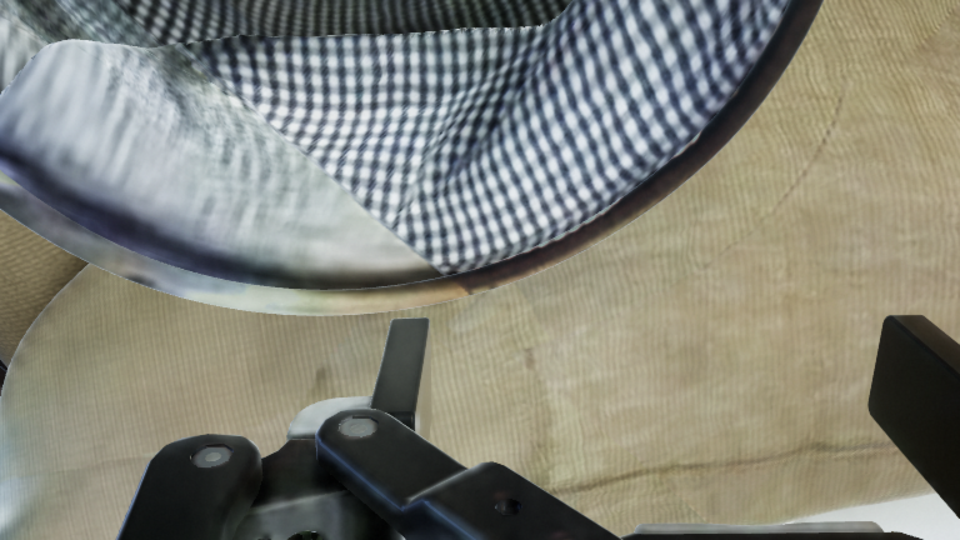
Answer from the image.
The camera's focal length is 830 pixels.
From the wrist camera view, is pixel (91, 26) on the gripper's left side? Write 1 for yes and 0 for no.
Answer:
1
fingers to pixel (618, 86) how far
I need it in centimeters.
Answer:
Around 14.1 centimeters, I'd say.
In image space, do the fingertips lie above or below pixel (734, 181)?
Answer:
In the photo, the fingertips are below pixel (734, 181).
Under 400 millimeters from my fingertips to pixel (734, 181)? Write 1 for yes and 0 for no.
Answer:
1
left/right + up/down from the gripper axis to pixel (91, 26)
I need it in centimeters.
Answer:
It's 18.9 centimeters to the left and 4.6 centimeters up.
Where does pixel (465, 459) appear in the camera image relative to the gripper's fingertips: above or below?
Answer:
Pixel (465, 459) appears below the gripper's fingertips in the camera image.
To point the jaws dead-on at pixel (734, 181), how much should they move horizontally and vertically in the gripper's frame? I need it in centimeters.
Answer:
Aligning the claw with pixel (734, 181) in gripper coordinates takes 10.5 centimeters to the right and 4.2 centimeters down.
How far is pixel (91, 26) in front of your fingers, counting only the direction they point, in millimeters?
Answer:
Around 191 millimeters to go.
